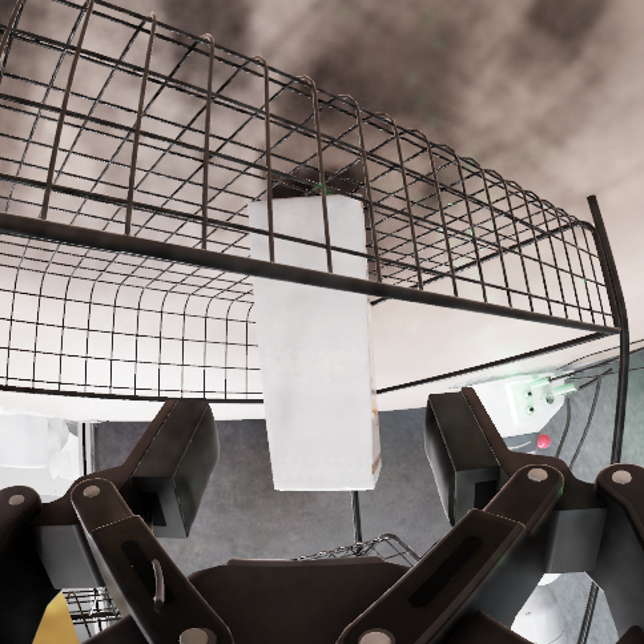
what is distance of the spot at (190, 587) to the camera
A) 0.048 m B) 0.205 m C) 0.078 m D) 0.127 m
C

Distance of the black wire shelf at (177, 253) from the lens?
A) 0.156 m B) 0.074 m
B

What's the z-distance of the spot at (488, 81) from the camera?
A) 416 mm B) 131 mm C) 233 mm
B

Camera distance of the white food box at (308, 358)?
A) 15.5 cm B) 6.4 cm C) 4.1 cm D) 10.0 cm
A

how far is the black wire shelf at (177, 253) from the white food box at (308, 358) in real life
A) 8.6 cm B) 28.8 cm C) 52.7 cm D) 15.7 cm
A

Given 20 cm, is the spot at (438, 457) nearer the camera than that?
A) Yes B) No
A

